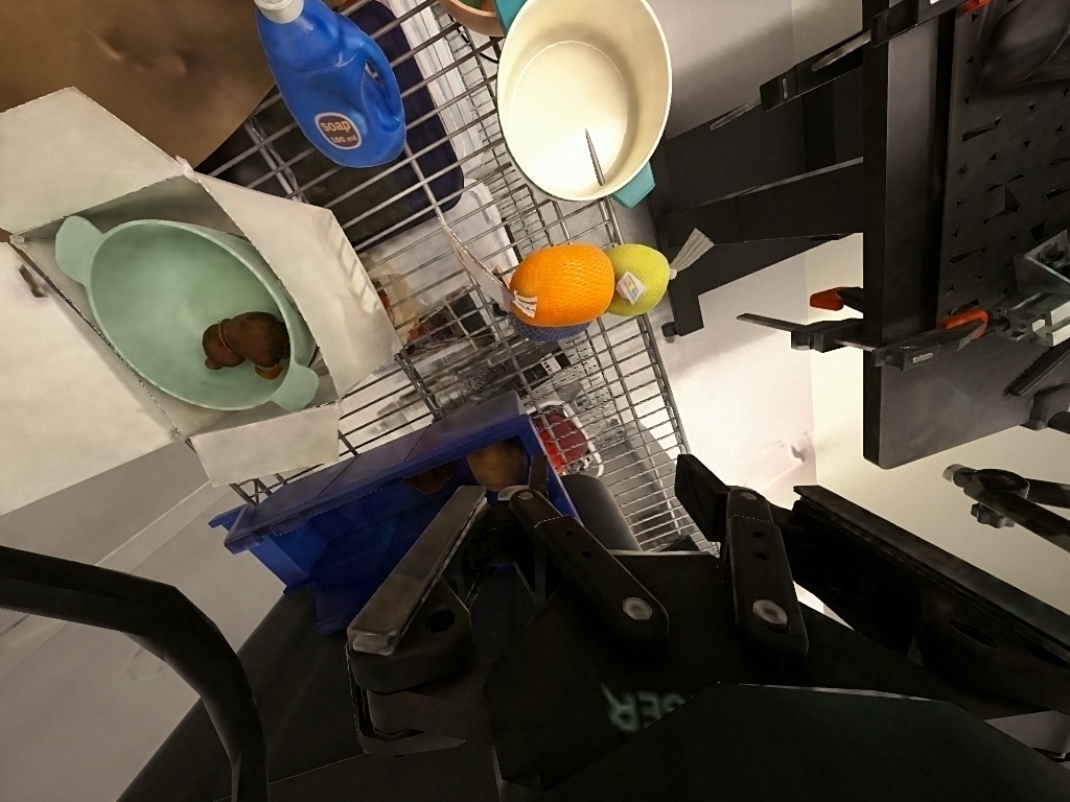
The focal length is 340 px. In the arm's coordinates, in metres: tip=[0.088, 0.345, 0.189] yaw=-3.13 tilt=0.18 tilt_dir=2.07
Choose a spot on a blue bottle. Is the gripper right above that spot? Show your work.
Blue bottle: pixel (334, 102)
Going straight down, the gripper lands at: (556, 353)
Gap right in the picture ≈ -0.157 m
Gap up in the picture ≈ 0.196 m
Picture right, in the arm's axes = (cos(yaw), sin(yaw)) = (cos(-3.13), sin(-3.13)) = (-1.000, -0.012)
Picture up, in the arm's axes = (-sin(yaw), cos(yaw)) = (0.012, -1.000)
Move = gap right × picture right + gap up × picture up = -0.157 × (-1.000, -0.012) + 0.196 × (0.012, -1.000) = (0.159, -0.194) m
Goal = tip + move = (0.088, 0.345) + (0.159, -0.194) = (0.247, 0.151) m
Distance to move = √(0.159² + (-0.194)²) = 0.251 m
Lined up (within 0.02 m)? 0.251 ≥ 0.02, so no
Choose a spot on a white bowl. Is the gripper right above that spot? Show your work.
White bowl: pixel (555, 46)
Going straight down, the gripper lands at: (556, 353)
Gap right in the picture ≈ -0.003 m
Gap up in the picture ≈ 0.251 m
Picture right, in the arm's axes = (cos(yaw), sin(yaw)) = (cos(-3.13), sin(-3.13)) = (-1.000, -0.012)
Picture up, in the arm's axes = (-sin(yaw), cos(yaw)) = (0.012, -1.000)
Move = gap right × picture right + gap up × picture up = -0.003 × (-1.000, -0.012) + 0.251 × (0.012, -1.000) = (0.006, -0.251) m
Goal = tip + move = (0.088, 0.345) + (0.006, -0.251) = (0.094, 0.094) m
Distance to move = √(0.006² + (-0.251)²) = 0.251 m
Lined up (within 0.02 m)? 0.251 ≥ 0.02, so no
